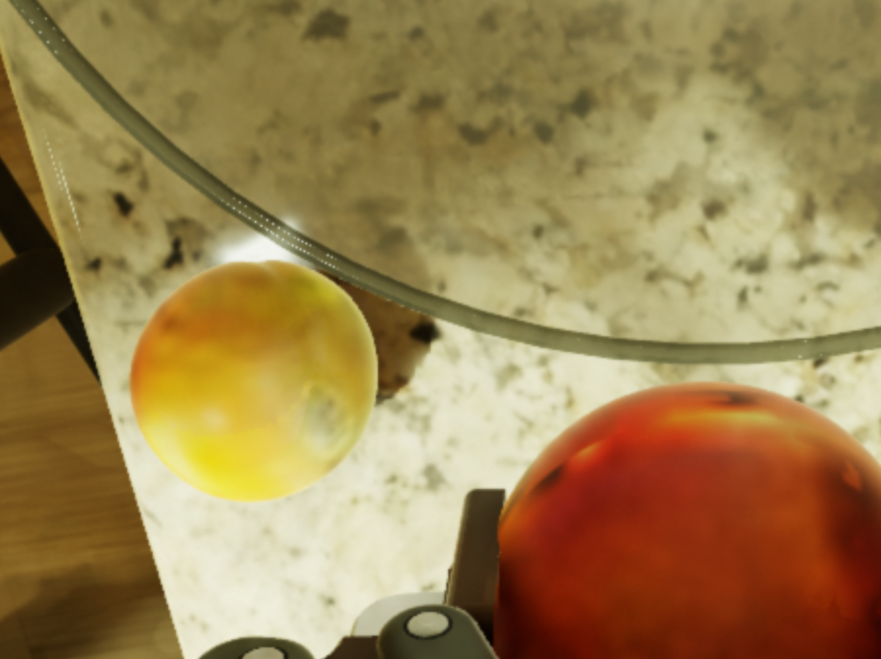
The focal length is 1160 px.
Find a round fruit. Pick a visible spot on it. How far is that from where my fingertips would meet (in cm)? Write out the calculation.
Where the fingertips would meet: pixel (692, 530), depth ≈ 18.7 cm
Round fruit: pixel (247, 378), depth ≈ 27.1 cm
Ahead = object depth − fingertip depth = 27.1 − 18.7 = 8.4 cm
Right of the fingertips ≈ -9.7 cm
Down from the fingertips ≈ -1.2 cm
Straight-line distance = √(ahead² + right² + down²) = √(8.4² + (-9.7)² + (-1.2)²) = 12.9 cm
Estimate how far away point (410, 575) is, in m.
0.345
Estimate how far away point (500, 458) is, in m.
0.336
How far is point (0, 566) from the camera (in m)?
1.373
